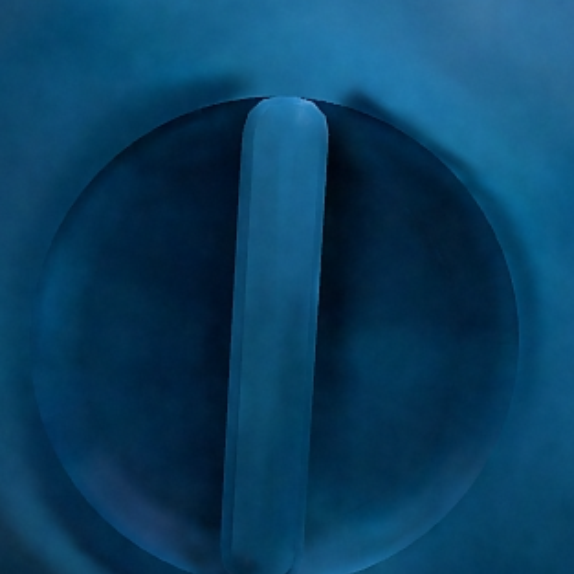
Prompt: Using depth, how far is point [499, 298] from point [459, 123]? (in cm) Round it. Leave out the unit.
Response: 2

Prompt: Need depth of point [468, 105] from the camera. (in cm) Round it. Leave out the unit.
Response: 15

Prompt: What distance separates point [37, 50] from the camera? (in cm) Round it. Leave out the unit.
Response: 15

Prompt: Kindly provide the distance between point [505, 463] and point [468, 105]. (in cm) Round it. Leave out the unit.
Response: 4

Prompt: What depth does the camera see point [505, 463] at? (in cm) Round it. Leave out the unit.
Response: 15

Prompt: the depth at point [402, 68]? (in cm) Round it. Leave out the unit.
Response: 15

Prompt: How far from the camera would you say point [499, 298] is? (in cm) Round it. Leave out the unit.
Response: 15

